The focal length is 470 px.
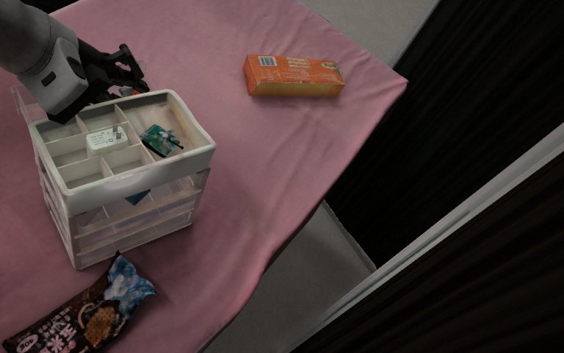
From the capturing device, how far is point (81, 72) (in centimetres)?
59.7

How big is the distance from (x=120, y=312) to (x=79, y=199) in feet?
0.737

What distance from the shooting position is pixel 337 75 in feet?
3.733

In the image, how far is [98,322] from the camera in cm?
70.5

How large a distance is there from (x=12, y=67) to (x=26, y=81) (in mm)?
26

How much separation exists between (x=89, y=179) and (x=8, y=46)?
19.2 centimetres

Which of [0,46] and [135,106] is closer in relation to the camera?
[0,46]

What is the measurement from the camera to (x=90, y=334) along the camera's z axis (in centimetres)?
69.5

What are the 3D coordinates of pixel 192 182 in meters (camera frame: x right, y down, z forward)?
(-0.145, 0.010, 0.765)

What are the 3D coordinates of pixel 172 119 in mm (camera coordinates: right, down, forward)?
(-173, -89, 738)

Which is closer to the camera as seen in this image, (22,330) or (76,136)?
(76,136)

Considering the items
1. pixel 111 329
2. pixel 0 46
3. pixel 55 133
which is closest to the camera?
pixel 0 46

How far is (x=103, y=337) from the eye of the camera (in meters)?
0.701

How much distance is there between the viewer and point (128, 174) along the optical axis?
1.979ft

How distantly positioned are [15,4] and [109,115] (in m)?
0.206

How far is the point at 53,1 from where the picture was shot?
1198mm

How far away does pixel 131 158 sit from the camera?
0.670 meters
